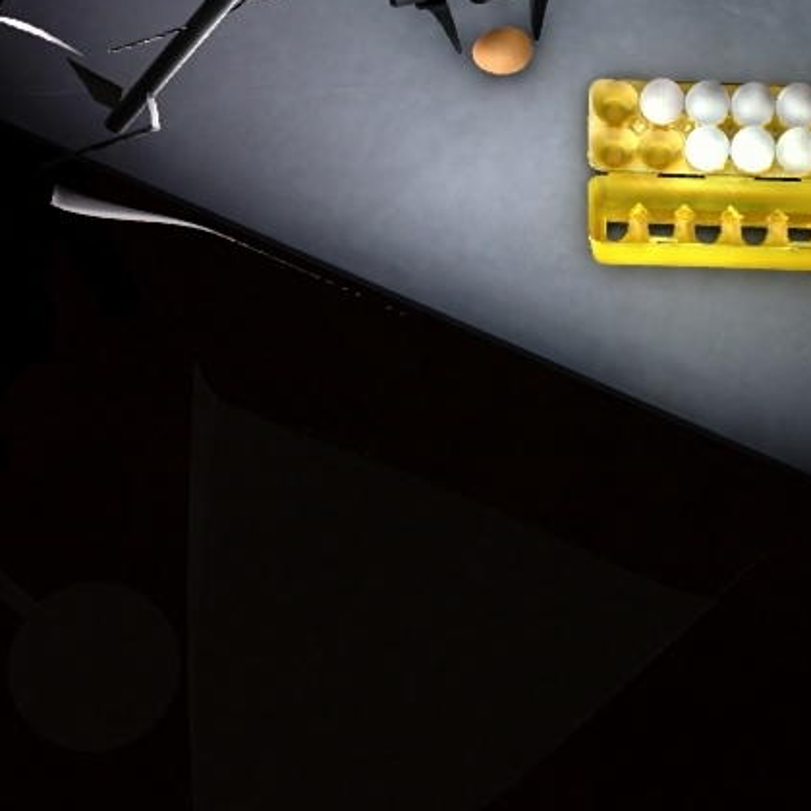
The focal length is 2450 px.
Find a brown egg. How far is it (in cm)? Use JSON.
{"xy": [514, 53], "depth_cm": 231.1}
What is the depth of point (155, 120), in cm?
195.9
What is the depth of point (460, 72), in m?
2.343
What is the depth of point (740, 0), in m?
2.384
